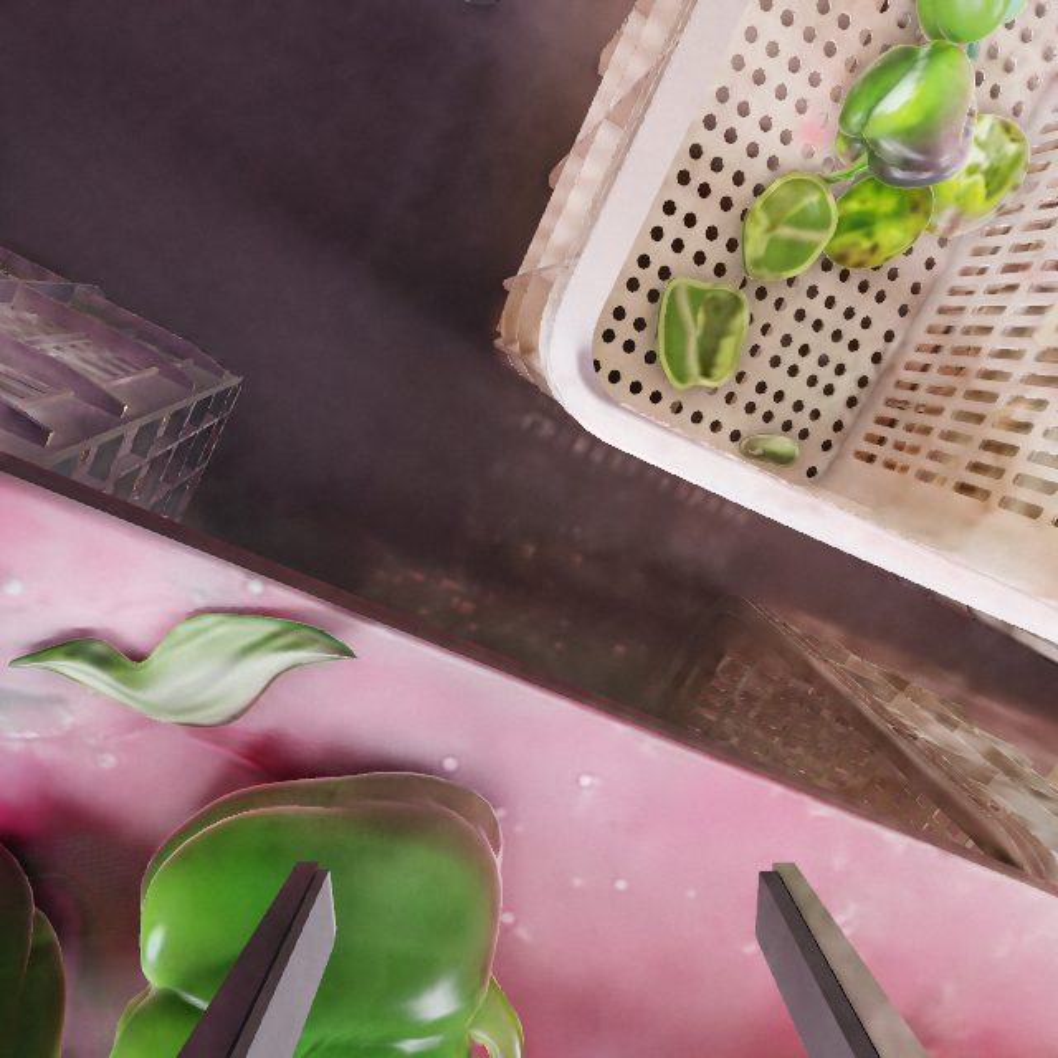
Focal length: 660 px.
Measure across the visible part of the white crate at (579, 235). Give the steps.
Real size ≈ 38.0 cm
Opposite edges: (499, 321), (1041, 321)
Apparent size = 1041 - 499 = 542 px
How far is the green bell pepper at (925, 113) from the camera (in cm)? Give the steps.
Real size ≈ 9.2 cm
Opposite edges: (841, 110), (976, 116)
Apparent size = √((976 - 841)² + (116 - 110)²) = 135 px
Distance = focal length × real size / apparent size = 660 × 9.2 / 135 = 45.0 cm
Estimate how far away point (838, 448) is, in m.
0.586
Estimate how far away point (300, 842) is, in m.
0.165
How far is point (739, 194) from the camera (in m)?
0.505
